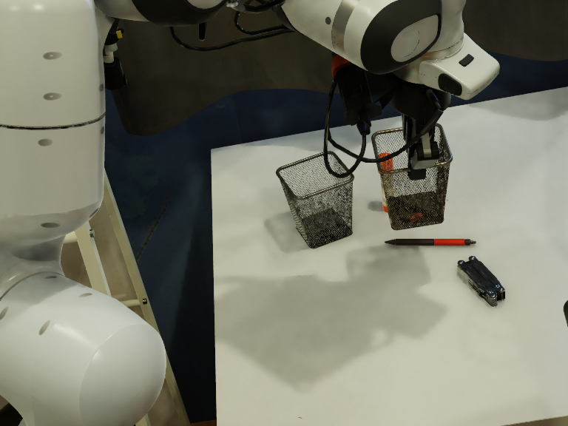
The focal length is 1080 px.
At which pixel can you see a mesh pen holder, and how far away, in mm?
(394, 214), 1495 mm

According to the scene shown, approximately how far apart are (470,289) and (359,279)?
0.533 feet

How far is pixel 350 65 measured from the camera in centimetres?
129.0

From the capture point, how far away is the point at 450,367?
1.400 meters

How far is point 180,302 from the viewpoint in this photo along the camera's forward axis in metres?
2.180

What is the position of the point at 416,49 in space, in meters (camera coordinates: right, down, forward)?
(0.143, -0.176, 1.163)

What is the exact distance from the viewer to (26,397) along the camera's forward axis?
83.6 centimetres

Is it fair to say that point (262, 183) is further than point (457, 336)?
Yes

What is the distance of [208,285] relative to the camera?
7.083 feet

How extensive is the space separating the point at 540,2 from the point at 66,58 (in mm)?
1076

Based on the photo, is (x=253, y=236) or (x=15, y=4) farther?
(x=253, y=236)

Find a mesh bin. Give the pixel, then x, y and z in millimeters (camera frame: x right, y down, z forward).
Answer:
(326, 222), at (65, 14, 1657)

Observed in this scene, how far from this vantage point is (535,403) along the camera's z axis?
1.328 meters

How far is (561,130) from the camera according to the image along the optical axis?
5.918 feet

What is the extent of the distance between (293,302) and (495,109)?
22.93 inches

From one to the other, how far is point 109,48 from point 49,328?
664 millimetres

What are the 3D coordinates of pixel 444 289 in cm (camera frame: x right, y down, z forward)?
(22.7, 10.8, 152.4)

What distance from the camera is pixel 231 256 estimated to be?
165.9cm

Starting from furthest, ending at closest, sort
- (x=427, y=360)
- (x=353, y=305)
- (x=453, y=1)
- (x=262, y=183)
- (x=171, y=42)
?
(x=262, y=183), (x=171, y=42), (x=353, y=305), (x=427, y=360), (x=453, y=1)
